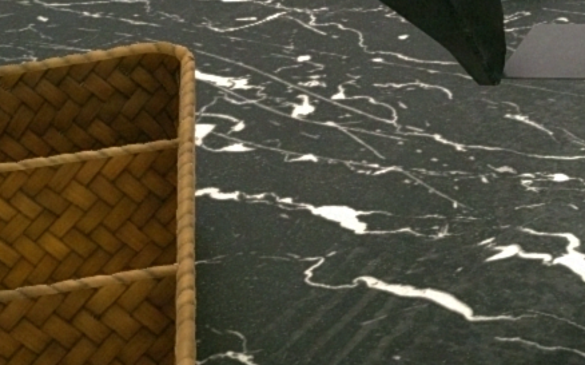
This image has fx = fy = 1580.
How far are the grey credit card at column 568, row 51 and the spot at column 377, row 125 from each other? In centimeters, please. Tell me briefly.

Straight line: 20.7 centimeters.

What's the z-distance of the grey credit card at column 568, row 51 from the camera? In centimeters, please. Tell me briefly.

That's 46.1 centimeters.

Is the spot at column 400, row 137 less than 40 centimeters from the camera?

no

